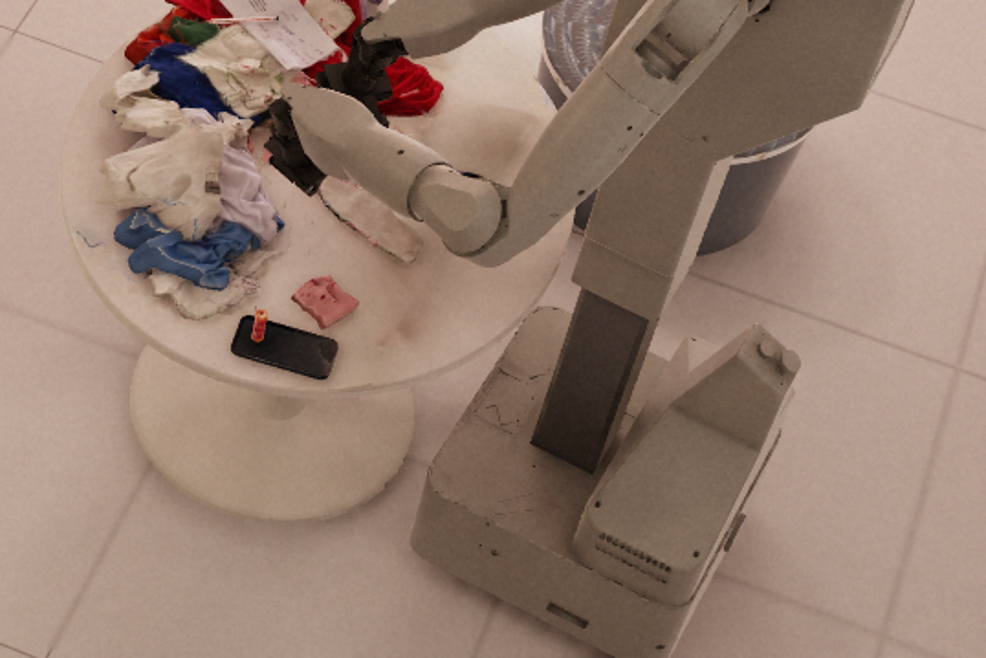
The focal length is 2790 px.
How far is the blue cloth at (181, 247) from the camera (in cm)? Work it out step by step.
Real size: about 19.5 cm
Opposite edges: (113, 234), (234, 258)
Size in pixels = sqrt((234 - 113)^2 + (258 - 234)^2) = 123 px
Depth = focal length * real size / size in pixels = 2790 * 19.5 / 123 = 442.3 cm
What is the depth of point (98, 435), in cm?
497.9
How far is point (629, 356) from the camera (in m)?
4.565
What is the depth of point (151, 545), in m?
4.841
